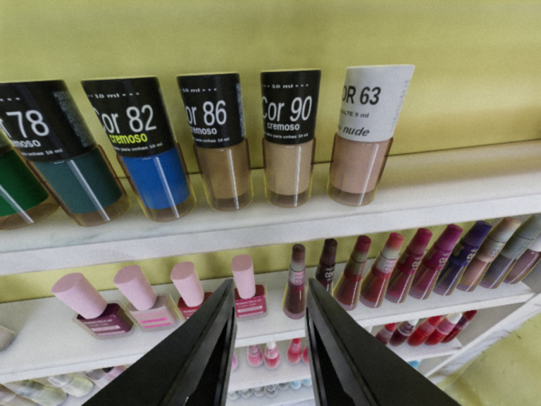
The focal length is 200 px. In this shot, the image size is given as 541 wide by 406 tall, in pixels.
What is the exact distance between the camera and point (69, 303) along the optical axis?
15.1 cm

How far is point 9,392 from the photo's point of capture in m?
0.23

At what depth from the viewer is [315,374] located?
71 millimetres

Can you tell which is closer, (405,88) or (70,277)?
(405,88)

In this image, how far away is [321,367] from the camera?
0.07m

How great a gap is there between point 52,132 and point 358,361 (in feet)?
0.44

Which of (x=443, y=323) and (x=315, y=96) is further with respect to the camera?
(x=443, y=323)

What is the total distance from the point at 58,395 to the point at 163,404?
381 millimetres

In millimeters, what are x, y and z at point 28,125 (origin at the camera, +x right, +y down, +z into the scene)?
(-95, -30, 78)

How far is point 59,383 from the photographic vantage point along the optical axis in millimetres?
228

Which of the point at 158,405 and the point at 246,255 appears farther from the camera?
the point at 246,255

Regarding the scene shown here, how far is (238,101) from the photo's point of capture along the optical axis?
88 millimetres

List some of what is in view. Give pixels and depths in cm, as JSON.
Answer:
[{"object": "nail polish bottle", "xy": [103, 319], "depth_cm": 16.9}, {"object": "teal polish bottle", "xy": [101, 198], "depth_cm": 10.3}, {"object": "brown polish bottle", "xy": [231, 190], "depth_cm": 10.6}]

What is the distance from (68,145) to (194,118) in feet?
0.19

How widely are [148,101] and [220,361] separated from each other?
106mm

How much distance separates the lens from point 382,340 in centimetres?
26.6

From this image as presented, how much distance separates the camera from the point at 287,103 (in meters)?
0.08

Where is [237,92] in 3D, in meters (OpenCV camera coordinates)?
(-0.015, -0.048, 0.086)
